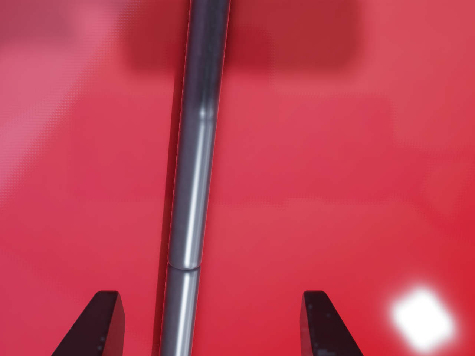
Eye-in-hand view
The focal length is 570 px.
how much left or right till im lined up with the spot at pixel [195, 19]
Probably 0.7 cm left.

tool tip to the dark grey metal rod, distance please
Something like 6.6 cm.

The spot at pixel [195, 19] — how far ahead of the fingertips along the approach axis?
About 8.0 cm.

